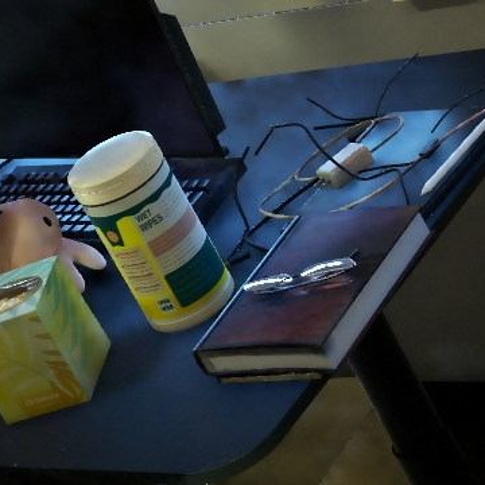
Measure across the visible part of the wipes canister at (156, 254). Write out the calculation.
Real span ≈ 10.6 cm
Edges: (121, 274), (203, 228)
Span in the image = sqrt((203 - 121)^2 + (274 - 228)^2) = 94 px
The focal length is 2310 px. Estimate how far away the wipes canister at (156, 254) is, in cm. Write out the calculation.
Depth = focal length * real span / span in the image = 2310 * 10.6 / 94 = 260.5 cm
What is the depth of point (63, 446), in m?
2.531
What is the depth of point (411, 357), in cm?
349.2
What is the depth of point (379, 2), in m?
3.065
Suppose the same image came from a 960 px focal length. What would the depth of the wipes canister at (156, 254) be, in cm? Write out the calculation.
Depth = focal length * real span / span in the image = 960 * 10.6 / 94 = 108.3 cm
